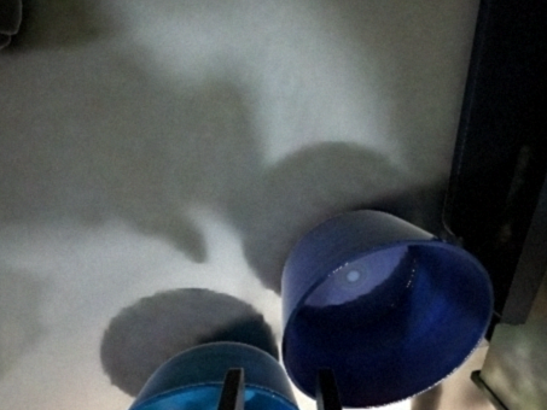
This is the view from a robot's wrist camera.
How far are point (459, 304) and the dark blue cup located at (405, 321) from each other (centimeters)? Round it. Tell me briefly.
Just about 4 centimeters.

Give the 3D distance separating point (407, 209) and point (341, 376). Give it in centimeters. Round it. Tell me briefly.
Close to 11 centimeters.

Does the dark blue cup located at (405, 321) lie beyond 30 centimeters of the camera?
nope

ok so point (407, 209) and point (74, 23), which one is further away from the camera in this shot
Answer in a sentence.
Point (407, 209), it's more distant.

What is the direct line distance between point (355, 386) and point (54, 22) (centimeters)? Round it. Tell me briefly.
Straight line: 24 centimeters.

